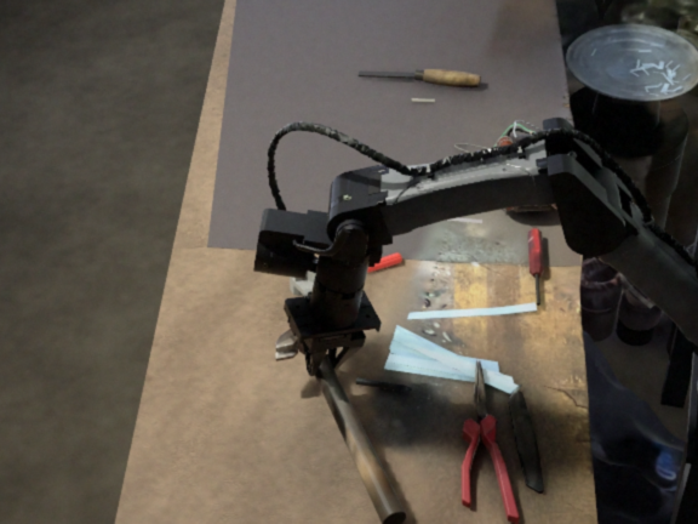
Operator: distance from camera to the round grey disc at (x=602, y=79)? Answer in meters.
Robot: 2.47 meters.
Operator: For this photo, is the long white strip at (x=422, y=315) or the hammer at (x=361, y=459) closer to the camera?
Robot: The hammer.
Operator: For this image, is the spot at pixel (x=411, y=72) less than 5 meters away from the camera? True or false?
Robot: True.
Operator: Which one's nearer, the red handled pliers at (x=487, y=432) or the spot at pixel (x=401, y=279)?
Robot: The red handled pliers at (x=487, y=432).
